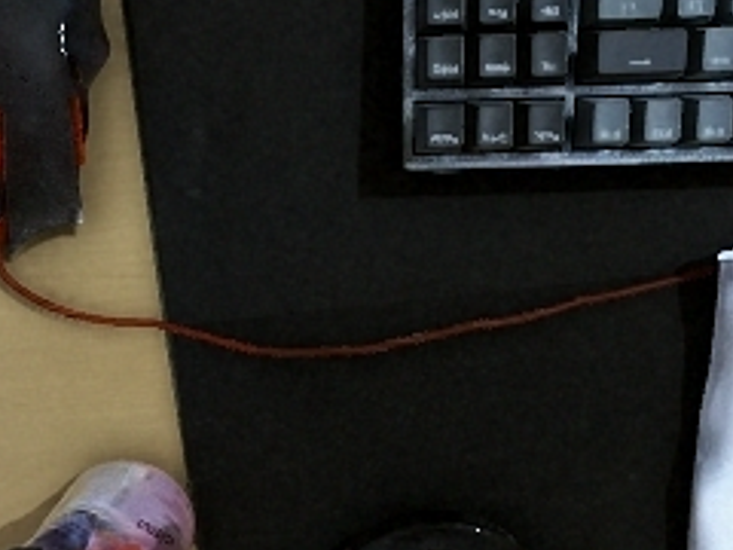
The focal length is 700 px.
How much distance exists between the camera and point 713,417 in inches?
12.81

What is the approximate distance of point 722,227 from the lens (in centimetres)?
32.7

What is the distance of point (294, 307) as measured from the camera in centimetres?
32.3

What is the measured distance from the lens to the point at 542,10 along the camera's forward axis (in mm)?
278

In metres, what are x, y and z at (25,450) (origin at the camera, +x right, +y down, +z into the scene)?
(-0.171, 0.088, 0.329)

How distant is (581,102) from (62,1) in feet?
0.665

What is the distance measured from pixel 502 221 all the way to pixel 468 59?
7.2 centimetres

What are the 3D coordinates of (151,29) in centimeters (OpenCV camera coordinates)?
(-9.1, -10.0, 30.3)

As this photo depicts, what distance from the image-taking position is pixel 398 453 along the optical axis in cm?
33.5

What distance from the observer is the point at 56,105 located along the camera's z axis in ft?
0.914

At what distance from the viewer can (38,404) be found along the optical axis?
32.6 cm

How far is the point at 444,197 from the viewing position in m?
0.319

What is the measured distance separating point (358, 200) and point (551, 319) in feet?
0.339

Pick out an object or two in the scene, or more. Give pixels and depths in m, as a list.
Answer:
- black computer mouse [25,151]: 0.280 m
